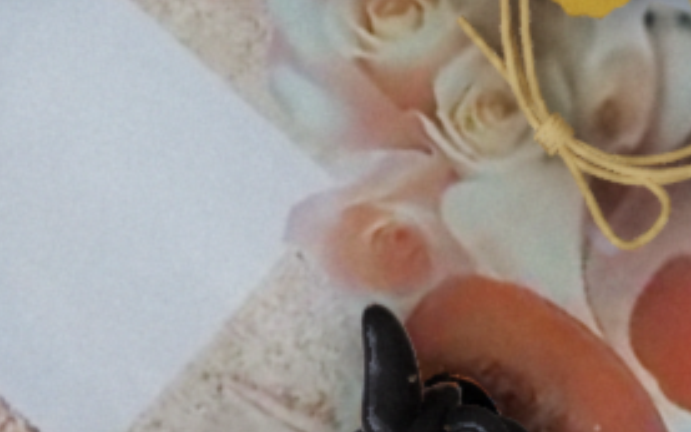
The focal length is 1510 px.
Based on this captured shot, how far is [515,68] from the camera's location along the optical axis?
25.8 centimetres

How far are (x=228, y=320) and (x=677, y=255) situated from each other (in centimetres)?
7.8

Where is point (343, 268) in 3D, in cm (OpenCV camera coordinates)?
(0.0, 0.9, 25.7)

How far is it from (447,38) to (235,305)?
0.06 m

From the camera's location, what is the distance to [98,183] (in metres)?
0.26

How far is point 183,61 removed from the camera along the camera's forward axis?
26.2 centimetres

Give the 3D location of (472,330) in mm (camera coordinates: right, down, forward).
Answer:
(22, 19, 255)

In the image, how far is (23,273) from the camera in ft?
0.84

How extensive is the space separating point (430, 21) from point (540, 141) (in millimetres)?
28

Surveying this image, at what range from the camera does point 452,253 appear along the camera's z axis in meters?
0.26

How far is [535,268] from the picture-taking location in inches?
10.10

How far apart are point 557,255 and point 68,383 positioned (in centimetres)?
8.6

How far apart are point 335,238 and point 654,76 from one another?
0.06 metres

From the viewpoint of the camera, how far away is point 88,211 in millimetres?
258

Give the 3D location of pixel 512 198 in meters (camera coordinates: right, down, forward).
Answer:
(0.029, -0.003, 0.259)

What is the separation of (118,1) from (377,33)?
0.04 meters

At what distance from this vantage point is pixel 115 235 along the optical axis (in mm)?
257

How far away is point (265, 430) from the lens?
0.833 ft
